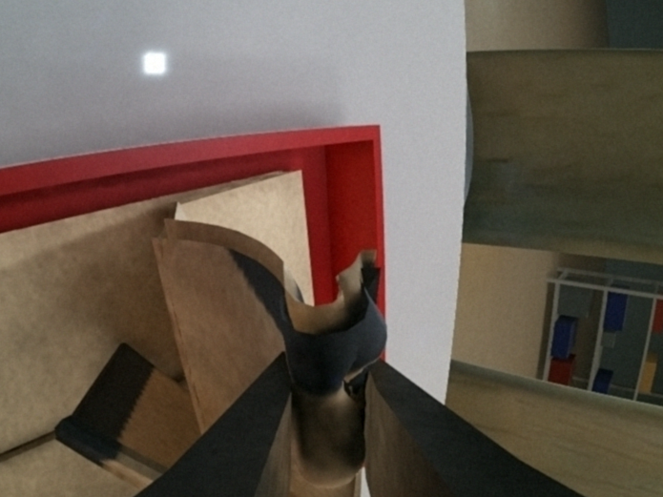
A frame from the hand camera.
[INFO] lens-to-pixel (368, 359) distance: 7 cm
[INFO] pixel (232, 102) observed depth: 24 cm
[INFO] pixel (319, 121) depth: 29 cm
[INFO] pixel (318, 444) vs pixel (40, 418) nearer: pixel (318, 444)
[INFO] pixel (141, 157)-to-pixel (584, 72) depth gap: 80 cm
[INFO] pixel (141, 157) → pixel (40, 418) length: 11 cm
